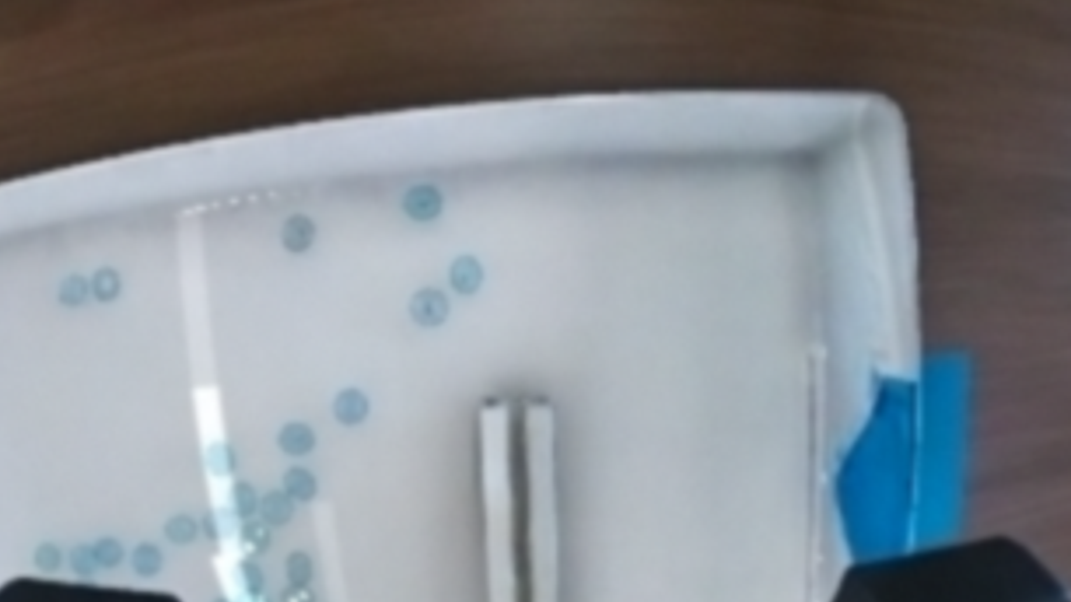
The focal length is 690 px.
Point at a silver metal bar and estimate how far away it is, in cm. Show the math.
Pixel: (523, 439)
Edges: (486, 551), (555, 550)
Size in pixels = sqrt((555 - 486)^2 + (551 - 550)^2) = 69 px
Actual size: about 1.9 cm
Depth = focal length * actual size / size in pixels = 690 * 1.9 / 69 = 19.0 cm
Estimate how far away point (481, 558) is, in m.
0.209
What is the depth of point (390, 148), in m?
0.179
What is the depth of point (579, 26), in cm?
19.6
